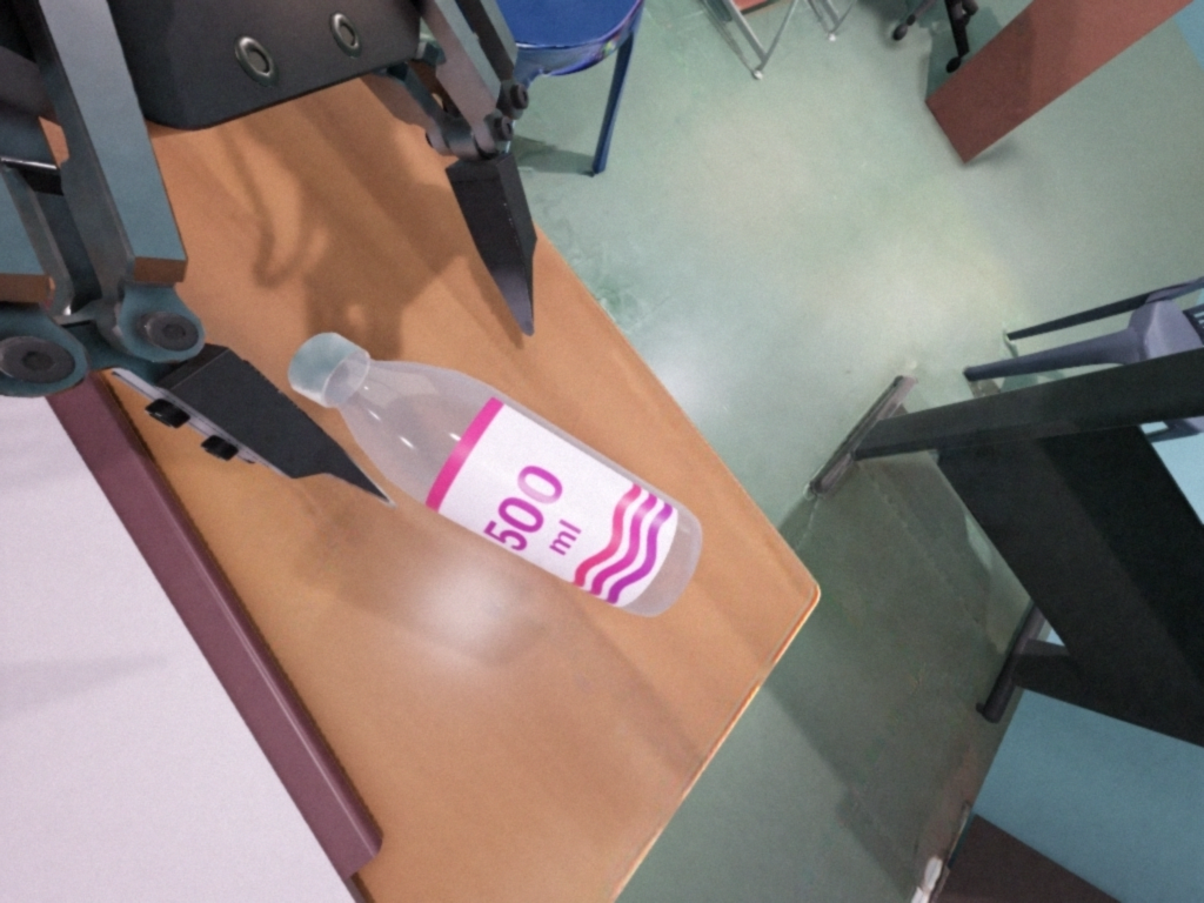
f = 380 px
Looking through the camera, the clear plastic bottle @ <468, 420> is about fifteen centimetres away.
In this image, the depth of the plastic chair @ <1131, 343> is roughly one hundred fifteen centimetres.
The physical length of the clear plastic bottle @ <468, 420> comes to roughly seventeen centimetres.
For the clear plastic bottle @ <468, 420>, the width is six centimetres.
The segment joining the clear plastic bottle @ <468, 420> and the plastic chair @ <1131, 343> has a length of one hundred ninety-five centimetres.
